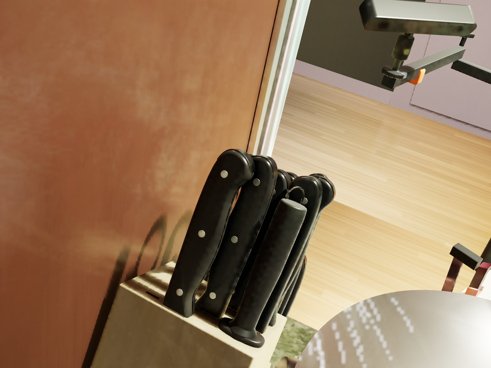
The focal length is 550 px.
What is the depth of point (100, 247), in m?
0.365
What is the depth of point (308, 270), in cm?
223.7
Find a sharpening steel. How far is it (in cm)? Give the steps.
Pixel: (276, 234)
Opposite edges: (237, 340), (305, 207)
Apparent span = √((305 - 237)² + (340 - 207)²) = 149 px
Real span ≈ 10.4 cm
Depth = focal length × real span / apparent span = 550 × 10.4 / 149 = 38.4 cm
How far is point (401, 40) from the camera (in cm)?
78.8
